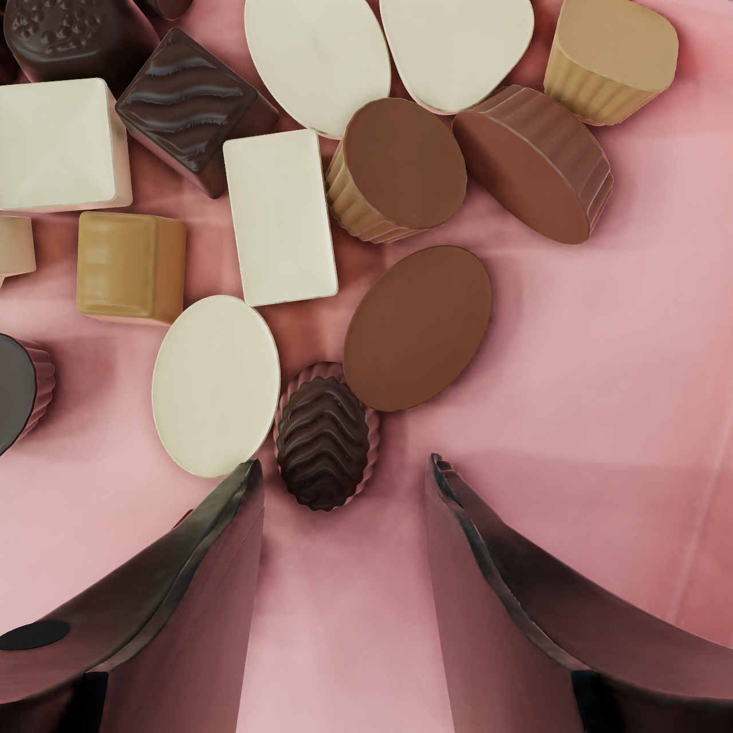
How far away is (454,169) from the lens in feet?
0.43

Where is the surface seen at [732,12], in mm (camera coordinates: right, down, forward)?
(79, -76, 132)

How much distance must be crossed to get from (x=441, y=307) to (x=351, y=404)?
0.03m

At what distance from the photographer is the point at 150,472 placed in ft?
0.50

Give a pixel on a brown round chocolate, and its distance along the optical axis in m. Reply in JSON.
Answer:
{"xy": [416, 158], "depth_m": 0.129}

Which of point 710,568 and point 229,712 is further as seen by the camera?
point 710,568

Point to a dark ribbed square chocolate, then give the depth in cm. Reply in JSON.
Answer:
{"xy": [173, 120], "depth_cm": 13.2}

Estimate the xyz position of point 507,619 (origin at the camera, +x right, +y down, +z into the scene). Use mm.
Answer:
(17, 31, 74)

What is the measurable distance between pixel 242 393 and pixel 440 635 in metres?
0.07

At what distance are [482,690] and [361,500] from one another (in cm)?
6.7

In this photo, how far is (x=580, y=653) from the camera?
0.06 meters

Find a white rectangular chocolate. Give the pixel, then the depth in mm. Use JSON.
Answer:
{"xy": [279, 169], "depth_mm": 134}

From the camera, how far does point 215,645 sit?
9.9cm

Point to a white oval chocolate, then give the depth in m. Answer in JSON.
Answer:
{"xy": [229, 390], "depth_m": 0.140}

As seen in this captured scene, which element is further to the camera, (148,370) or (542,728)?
(148,370)

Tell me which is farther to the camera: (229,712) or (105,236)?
(105,236)

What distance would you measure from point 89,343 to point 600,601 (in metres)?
0.13

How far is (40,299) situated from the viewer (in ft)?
0.50

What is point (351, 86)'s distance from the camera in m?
0.14

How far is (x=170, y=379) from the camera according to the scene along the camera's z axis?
0.14 metres

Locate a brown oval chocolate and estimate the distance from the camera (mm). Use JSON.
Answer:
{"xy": [559, 203], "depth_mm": 134}

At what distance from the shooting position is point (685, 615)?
0.15 m
